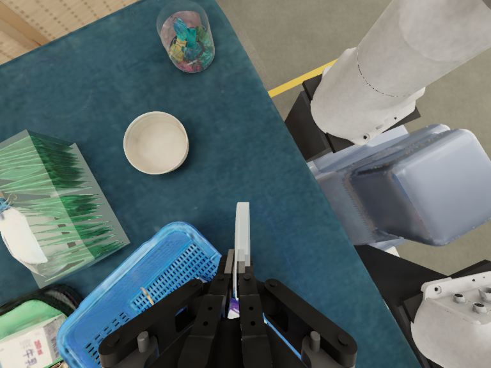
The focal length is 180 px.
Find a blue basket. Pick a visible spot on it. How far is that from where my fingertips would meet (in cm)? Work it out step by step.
Where the fingertips would meet: at (236, 262), depth ≈ 17.2 cm
Blue basket: at (157, 254), depth ≈ 31.3 cm
Forward = object depth − fingertip depth = 31.3 − 17.2 = 14.1 cm
Right of the fingertips ≈ -14.1 cm
Down from the fingertips ≈ 4.7 cm
Total distance = √(forward² + right² + down²) = √(14.1² + (-14.1)² + 4.7²) = 20.5 cm
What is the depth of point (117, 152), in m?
0.396
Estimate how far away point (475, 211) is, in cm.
37.9
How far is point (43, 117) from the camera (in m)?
0.400
